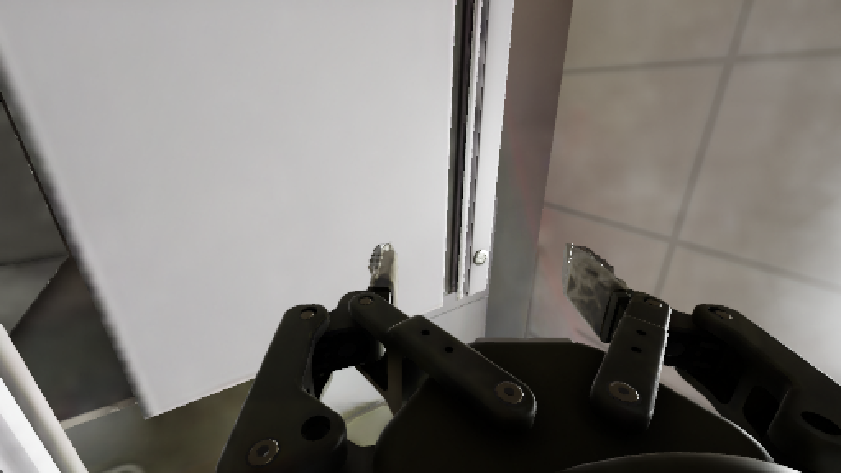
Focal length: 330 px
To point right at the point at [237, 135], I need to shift 0.146 m left and 0.059 m up.
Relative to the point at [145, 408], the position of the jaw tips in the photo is higher.
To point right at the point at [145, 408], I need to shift 0.226 m left and 0.125 m down.
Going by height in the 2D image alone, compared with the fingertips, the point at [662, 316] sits lower.
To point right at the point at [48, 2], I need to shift 0.203 m left and 0.121 m up.
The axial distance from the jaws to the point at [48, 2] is 0.022 m.
